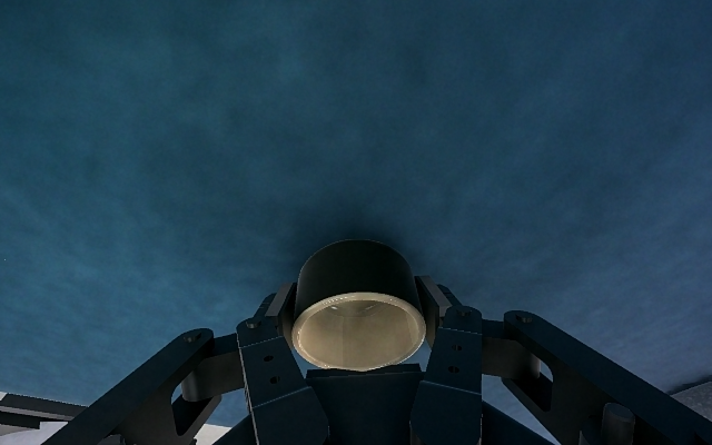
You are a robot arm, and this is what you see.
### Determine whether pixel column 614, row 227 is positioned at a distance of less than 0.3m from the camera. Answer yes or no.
yes

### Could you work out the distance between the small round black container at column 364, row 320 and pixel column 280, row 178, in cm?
8.9

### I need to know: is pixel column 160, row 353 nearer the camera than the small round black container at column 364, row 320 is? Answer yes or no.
yes

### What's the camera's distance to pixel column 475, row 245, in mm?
155

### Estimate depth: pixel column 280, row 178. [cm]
12.7

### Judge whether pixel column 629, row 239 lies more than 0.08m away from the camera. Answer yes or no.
yes

